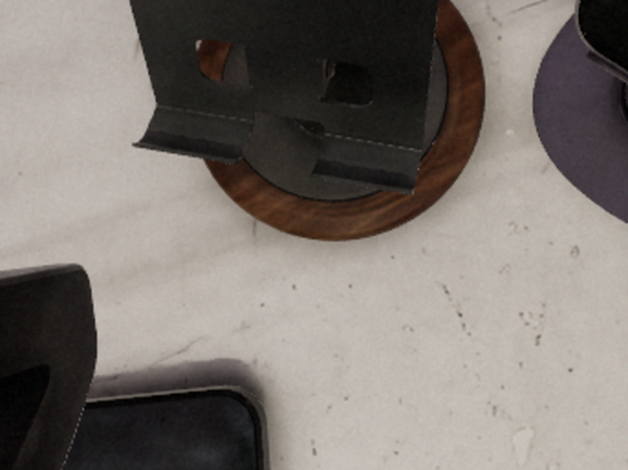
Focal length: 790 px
how far away is the spot at (341, 224) from the camera in this shot
(1) 17.6 cm
(2) 35.4 cm
(3) 25.0 cm
3
Need depth of the grey round phone stand at (627, 167) from the camera.
(1) 24.0 cm
(2) 14.2 cm
1
Would you say the spot at (4, 432) or the spot at (224, 191) is farther from the camera?
(1) the spot at (224, 191)
(2) the spot at (4, 432)
1
How far apart, point to point, are the spot at (235, 63) and the grey round phone stand at (627, 167)?
(1) 7.6 cm
(2) 12.9 cm
(3) 22.0 cm
2
Distance between the spot at (6, 132) and the spot at (61, 399) please
(1) 19.3 cm
(2) 35.2 cm
(3) 5.8 cm
(4) 10.6 cm
1
closer one? the spot at (61, 399) / the spot at (235, 63)
(1) the spot at (61, 399)
(2) the spot at (235, 63)
1
camera to the spot at (59, 90) distance pls
(1) 17.1 cm
(2) 27.6 cm
2
